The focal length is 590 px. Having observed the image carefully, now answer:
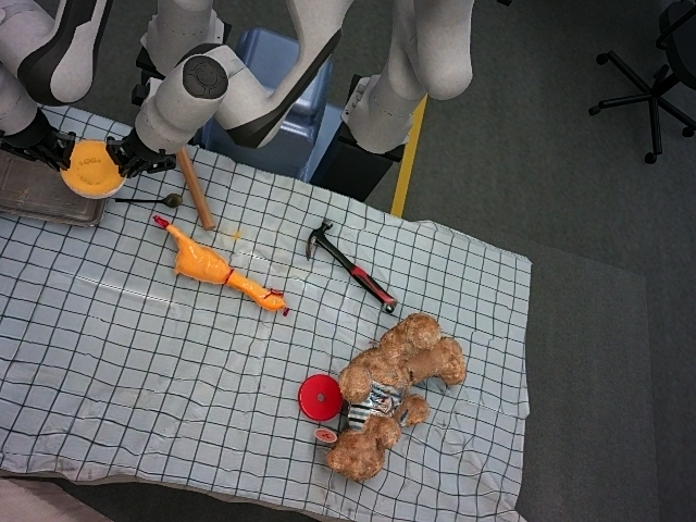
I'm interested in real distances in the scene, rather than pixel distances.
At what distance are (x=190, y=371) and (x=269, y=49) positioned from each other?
0.813m

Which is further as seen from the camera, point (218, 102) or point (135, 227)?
point (135, 227)

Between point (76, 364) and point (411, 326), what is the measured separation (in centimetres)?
63.9

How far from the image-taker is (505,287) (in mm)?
1477

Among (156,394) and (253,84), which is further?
(156,394)

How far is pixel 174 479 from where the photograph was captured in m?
1.087

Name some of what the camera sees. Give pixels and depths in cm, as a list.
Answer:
- wooden rolling pin (184,157): 130.0 cm
- red round disc (332,396): 122.6 cm
- brown teddy bear (408,365): 120.8 cm
- orange rubber chicken (208,269): 119.1 cm
- dark spoon (176,199): 128.0 cm

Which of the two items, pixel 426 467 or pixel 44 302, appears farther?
pixel 426 467

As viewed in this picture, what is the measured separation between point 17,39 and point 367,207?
0.822 m

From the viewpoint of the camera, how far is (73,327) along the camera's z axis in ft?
3.702

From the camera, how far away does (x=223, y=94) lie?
2.895 ft

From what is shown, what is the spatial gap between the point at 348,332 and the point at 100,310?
0.511m

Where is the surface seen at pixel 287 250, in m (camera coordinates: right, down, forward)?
(-0.136, -0.023, 1.326)

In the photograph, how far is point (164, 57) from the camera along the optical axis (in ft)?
4.358

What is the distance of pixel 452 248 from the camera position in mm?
1468

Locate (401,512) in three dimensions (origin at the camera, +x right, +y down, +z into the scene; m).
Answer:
(0.109, 0.512, 1.199)

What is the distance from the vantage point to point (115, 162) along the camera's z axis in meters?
1.061

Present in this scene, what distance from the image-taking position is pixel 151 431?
43.62 inches
